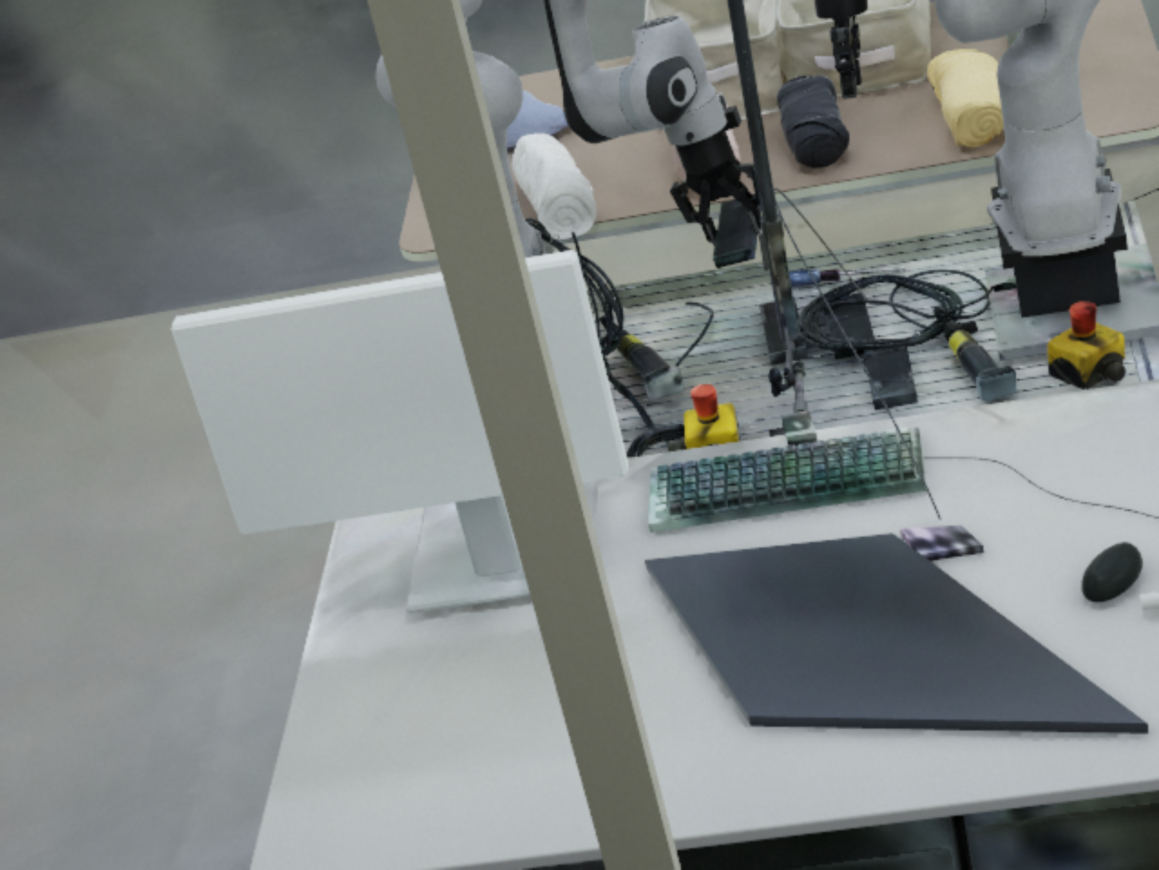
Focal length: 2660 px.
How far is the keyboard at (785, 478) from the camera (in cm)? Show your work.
Actual size ~ 35.8 cm
Edge pixels: (650, 499), (923, 458)
Apparent size = sqrt((923 - 650)**2 + (499 - 458)**2) = 276 px
Depth = focal length * actual size / apparent size = 2660 * 35.8 / 276 = 345.0 cm
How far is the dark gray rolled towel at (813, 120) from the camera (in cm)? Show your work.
Actual size ~ 9.1 cm
Edge pixels: (782, 130), (840, 113)
Apparent size = sqrt((840 - 782)**2 + (130 - 113)**2) = 60 px
Depth = focal length * actual size / apparent size = 2660 * 9.1 / 60 = 403.4 cm
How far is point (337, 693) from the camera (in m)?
3.29
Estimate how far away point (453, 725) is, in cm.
318.5
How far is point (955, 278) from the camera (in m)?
3.96
